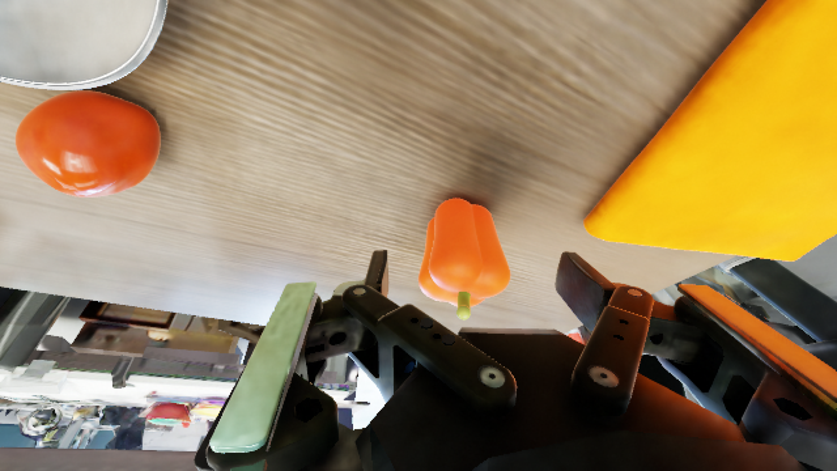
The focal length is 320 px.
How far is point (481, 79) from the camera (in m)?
0.14
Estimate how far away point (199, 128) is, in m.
0.15
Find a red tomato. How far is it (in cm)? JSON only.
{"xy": [76, 158], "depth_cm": 12.3}
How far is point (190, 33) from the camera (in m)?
0.12
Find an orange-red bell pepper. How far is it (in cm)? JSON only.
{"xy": [463, 253], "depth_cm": 15.6}
